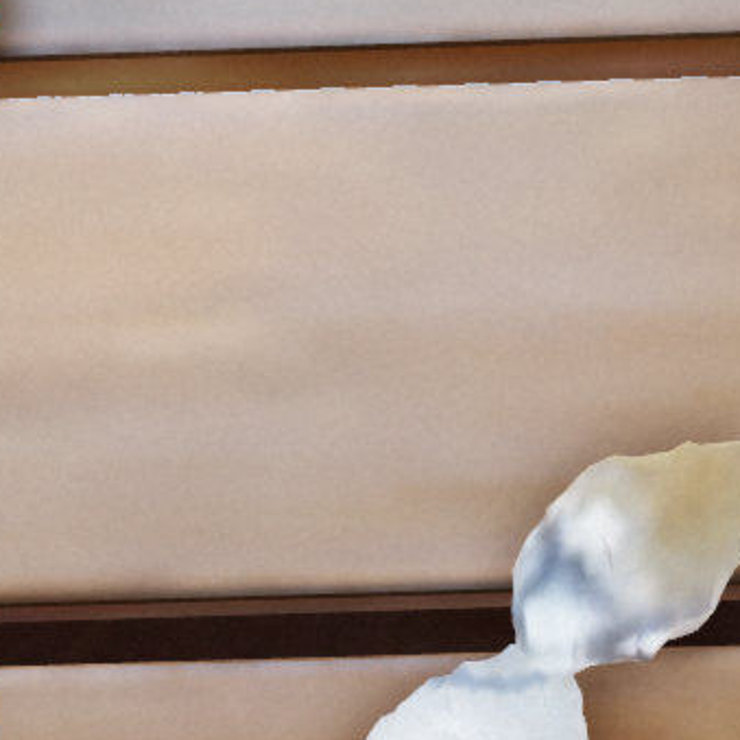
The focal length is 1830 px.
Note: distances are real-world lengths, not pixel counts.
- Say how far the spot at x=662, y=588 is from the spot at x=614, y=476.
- 1.2 cm
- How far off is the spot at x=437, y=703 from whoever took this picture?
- 17.3 cm
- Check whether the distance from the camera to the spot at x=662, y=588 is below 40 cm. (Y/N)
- Y
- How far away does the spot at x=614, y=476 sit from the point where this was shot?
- 17.3 cm
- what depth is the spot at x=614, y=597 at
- 16.7 cm
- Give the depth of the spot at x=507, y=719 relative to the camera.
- 16.9 cm
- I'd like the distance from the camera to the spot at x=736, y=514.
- 17.4 cm
